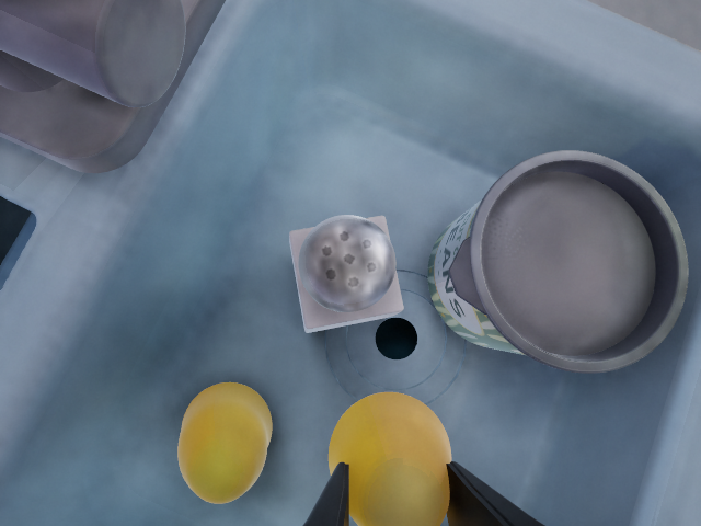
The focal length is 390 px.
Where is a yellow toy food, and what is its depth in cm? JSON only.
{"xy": [216, 439], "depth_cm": 11.5}
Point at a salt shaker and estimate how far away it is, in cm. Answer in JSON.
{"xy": [336, 260], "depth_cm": 8.9}
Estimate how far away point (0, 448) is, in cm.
10.2
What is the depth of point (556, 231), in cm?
12.1
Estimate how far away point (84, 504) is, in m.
0.13
